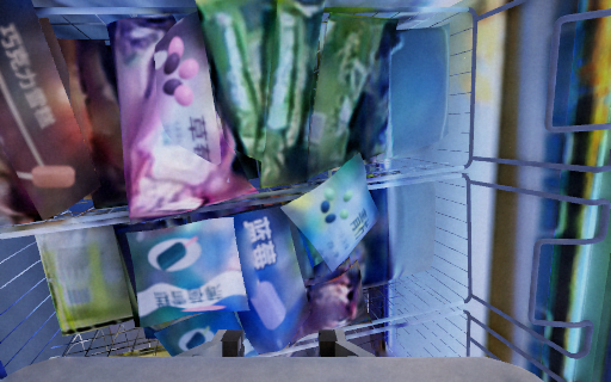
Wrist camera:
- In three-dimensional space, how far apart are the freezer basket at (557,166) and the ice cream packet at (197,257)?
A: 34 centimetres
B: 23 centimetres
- A
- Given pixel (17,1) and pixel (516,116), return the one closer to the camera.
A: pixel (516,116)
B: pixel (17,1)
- B
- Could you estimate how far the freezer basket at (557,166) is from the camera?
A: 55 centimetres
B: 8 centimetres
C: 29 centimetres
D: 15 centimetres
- C
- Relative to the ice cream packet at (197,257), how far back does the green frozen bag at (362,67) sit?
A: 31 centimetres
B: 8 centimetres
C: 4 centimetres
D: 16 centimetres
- C
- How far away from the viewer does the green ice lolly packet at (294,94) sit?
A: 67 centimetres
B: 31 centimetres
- B
